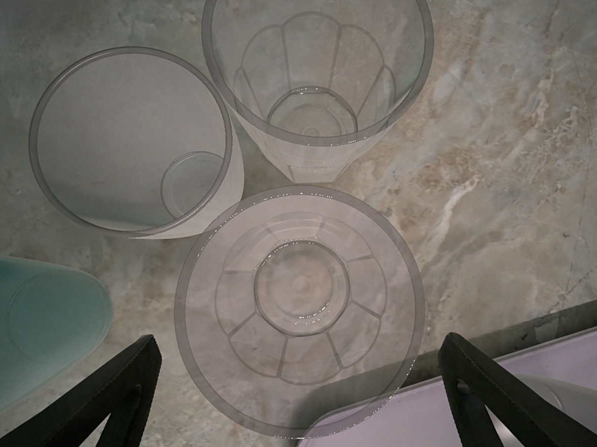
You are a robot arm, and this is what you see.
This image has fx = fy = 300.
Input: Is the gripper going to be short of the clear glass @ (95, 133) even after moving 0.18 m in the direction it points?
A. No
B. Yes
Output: A
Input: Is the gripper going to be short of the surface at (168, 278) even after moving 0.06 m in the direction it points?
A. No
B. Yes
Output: B
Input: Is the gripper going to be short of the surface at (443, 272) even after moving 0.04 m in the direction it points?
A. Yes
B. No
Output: A
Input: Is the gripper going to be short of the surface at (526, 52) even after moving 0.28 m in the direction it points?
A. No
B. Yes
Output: A
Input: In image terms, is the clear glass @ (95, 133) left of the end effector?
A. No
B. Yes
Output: B
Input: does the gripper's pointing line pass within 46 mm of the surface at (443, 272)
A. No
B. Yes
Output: A
